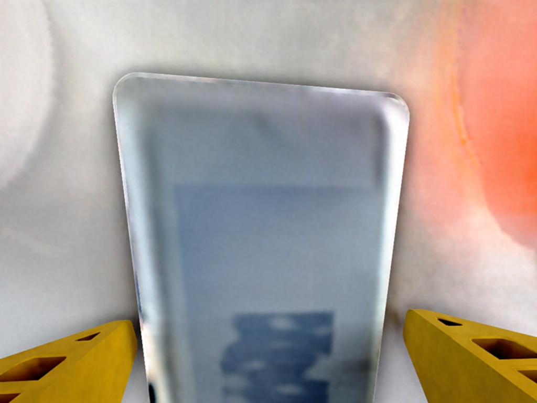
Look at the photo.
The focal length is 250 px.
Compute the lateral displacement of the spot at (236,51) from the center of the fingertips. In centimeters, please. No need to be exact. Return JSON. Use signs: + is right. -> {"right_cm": -1}
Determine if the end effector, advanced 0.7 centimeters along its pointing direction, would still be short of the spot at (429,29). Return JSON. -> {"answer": true}
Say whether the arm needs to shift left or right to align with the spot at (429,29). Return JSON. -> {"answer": "right"}
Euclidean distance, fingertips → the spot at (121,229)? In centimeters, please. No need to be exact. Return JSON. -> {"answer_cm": 6}
